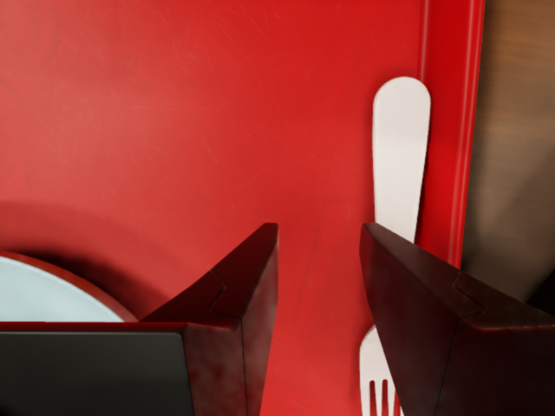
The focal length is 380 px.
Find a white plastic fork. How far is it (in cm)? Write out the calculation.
Position in the image: (392, 159)
Edge pixels: (372, 157), (424, 160)
Span in the image = sqrt((424 - 372)**2 + (160 - 157)**2) = 52 px
True span ~ 2.0 cm
Distance = focal length * true span / span in the image = 380 * 2.0 / 52 = 14.6 cm
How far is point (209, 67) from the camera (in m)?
0.151
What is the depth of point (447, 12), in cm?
13.8
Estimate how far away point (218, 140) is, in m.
0.158
